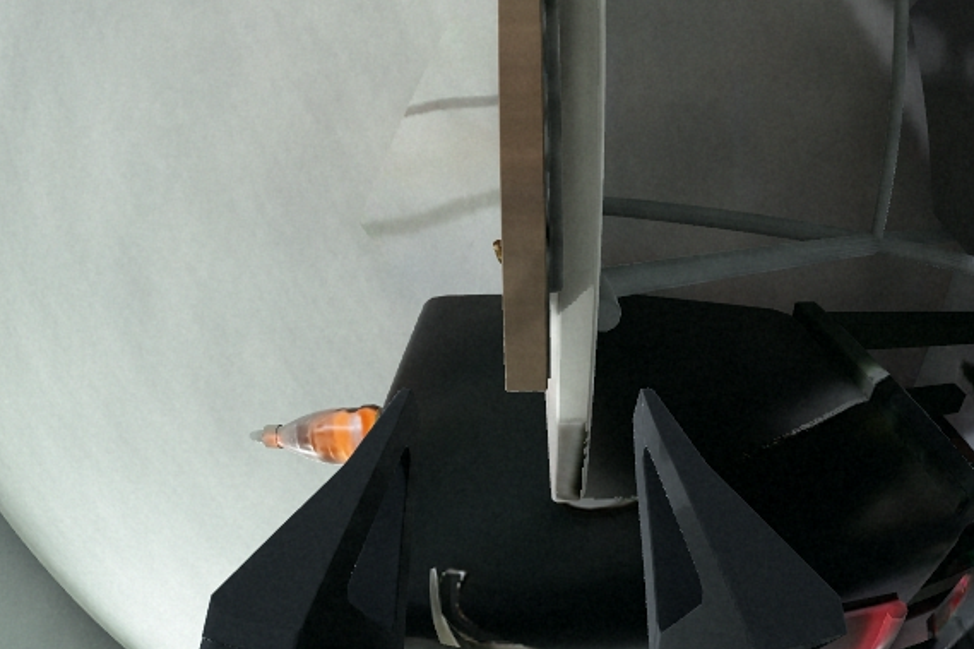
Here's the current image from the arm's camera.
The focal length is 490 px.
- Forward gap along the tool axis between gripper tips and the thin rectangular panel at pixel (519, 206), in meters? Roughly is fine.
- 0.03 meters
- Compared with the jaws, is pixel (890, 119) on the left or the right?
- right
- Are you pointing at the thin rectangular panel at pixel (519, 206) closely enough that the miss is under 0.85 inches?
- no
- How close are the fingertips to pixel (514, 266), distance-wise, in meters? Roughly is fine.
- 0.04 meters
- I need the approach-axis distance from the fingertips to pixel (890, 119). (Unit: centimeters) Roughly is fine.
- 29 centimeters
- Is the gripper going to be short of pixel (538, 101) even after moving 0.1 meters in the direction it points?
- no
